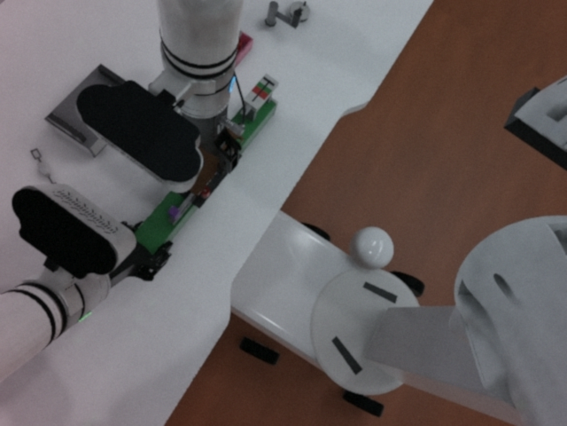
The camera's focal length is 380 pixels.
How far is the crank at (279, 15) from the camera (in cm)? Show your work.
True span ≈ 6.0 cm
Endpoints: (267, 12), (299, 22)
Apparent span = √((299 − 267)² + (22 − 12)²) = 34 px
Distance from the camera = focal length × true span / apparent span = 380 × 6.0 / 34 = 67.1 cm
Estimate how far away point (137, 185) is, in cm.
57.4
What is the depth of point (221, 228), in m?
0.581
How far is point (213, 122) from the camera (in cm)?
37.1
